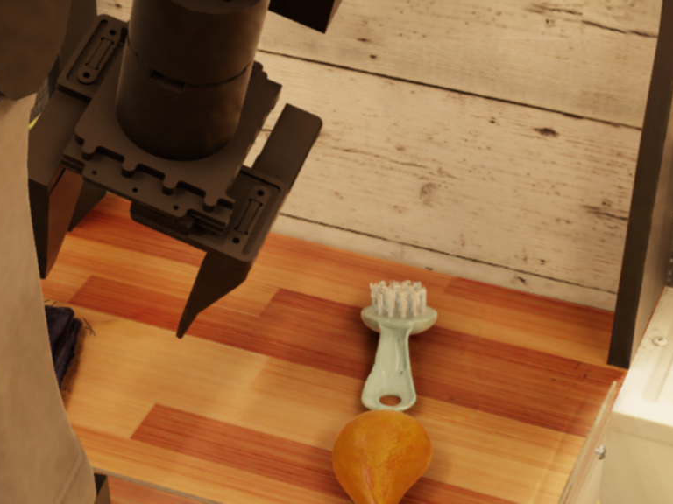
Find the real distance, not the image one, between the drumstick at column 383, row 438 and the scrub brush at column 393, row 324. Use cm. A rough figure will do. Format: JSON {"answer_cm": 11}
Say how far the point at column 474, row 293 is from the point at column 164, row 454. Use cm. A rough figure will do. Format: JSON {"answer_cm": 21}
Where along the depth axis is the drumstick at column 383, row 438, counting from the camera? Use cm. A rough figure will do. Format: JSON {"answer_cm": 93}
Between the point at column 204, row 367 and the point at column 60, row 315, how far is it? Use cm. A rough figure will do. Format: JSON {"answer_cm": 8}
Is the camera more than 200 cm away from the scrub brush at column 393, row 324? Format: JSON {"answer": false}
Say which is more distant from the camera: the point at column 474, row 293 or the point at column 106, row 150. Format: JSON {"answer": "point at column 474, row 293"}
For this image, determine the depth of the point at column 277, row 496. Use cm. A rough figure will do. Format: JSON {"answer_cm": 94}
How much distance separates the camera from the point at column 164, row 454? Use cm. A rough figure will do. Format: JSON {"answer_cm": 97}
